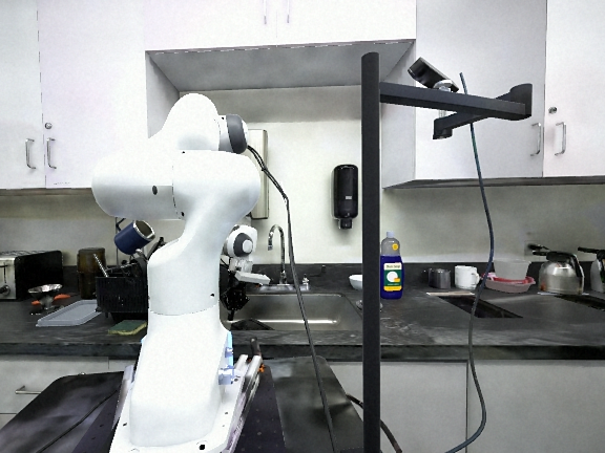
**depth of the wall cupboard door at pixel (x=7, y=31)
Report lengths in centimeters. A rough figure will do.**
86 cm.

**What's nearer the camera in this picture, the cutlery caddy at pixel (x=133, y=304) or the spot at (x=283, y=447)?**
The spot at (x=283, y=447).

**which one closer to camera, the spot at (x=575, y=201) or the spot at (x=352, y=56)?**
The spot at (x=352, y=56).

**Work out how far the spot at (x=173, y=79) is from the camera's viewpoint. Report lengths in centimeters. A rough figure will do.**
112 cm.

**Which is farther out, the spot at (x=218, y=435) or the spot at (x=122, y=108)?**
The spot at (x=122, y=108).

**Determine whether the spot at (x=390, y=205) is located at a distance greater than 200 cm from the camera.**
Nope.

